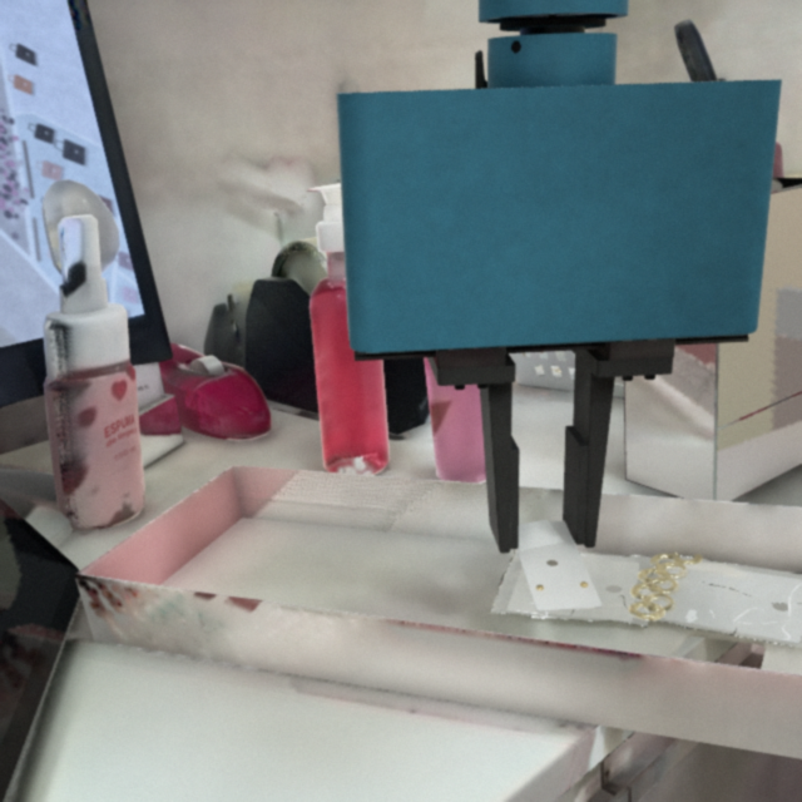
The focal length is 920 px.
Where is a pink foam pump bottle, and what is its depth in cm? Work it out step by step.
Pixel: (109, 455)
Opposite edges: (50, 453), (140, 444)
Apparent size = √((140 − 50)² + (453 − 444)²) = 90 px
Actual size ≈ 4.6 cm
Distance = focal length × actual size ÷ apparent size = 920 × 4.6 ÷ 90 = 47.0 cm
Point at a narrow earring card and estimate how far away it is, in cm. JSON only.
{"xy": [557, 570], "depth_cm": 33.7}
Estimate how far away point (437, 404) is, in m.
0.498
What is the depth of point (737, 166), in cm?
29.6
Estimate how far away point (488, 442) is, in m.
0.344
